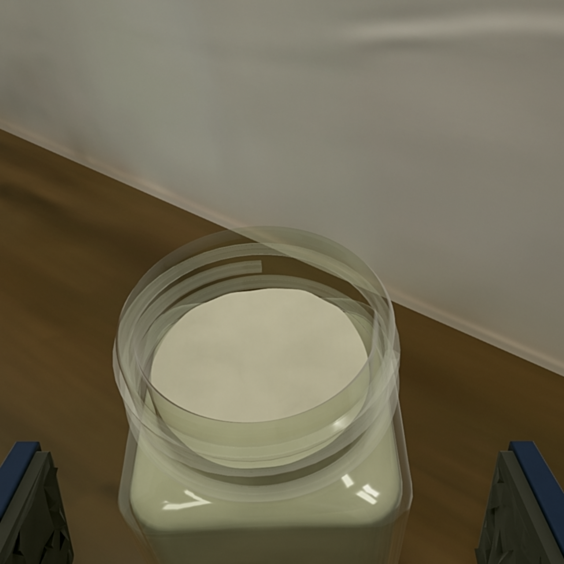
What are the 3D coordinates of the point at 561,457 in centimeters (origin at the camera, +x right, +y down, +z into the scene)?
(7.7, 4.9, 17.0)

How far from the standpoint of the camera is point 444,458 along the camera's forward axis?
0.564 feet

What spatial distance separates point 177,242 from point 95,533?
115 millimetres

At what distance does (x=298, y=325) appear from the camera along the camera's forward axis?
92mm

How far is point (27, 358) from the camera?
0.205m

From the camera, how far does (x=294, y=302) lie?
0.312 ft

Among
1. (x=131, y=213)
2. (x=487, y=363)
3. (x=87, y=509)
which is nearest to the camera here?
(x=87, y=509)

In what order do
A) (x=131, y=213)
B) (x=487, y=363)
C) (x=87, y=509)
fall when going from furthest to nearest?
1. (x=131, y=213)
2. (x=487, y=363)
3. (x=87, y=509)

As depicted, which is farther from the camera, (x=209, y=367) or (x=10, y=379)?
(x=10, y=379)

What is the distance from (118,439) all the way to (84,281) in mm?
72

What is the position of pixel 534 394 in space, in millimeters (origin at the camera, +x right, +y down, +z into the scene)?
(76, 34, 185)

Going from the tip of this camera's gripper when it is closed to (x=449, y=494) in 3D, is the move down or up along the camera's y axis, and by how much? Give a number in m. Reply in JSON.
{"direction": "down", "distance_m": 0.019}

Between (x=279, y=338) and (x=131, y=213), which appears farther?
(x=131, y=213)

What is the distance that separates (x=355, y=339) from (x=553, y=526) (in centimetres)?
3.6

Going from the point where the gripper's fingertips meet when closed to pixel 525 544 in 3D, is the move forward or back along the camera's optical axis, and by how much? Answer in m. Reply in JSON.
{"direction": "back", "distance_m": 0.018}

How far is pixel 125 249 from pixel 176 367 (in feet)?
0.535

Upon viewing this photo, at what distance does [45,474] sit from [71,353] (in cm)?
11.5

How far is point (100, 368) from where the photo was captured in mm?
200

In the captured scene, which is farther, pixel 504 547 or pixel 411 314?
pixel 411 314

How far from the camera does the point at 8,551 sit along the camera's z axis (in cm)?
8.2

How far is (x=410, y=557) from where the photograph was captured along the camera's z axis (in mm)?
154

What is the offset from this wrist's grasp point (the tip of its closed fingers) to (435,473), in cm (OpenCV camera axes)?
(4.3, 1.5, 6.5)

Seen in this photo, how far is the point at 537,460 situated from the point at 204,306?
0.056m

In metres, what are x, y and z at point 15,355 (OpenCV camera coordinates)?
(-0.089, 0.025, 0.206)

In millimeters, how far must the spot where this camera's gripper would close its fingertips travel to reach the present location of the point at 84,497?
87

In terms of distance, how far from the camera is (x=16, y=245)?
246mm

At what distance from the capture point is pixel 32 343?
0.686ft
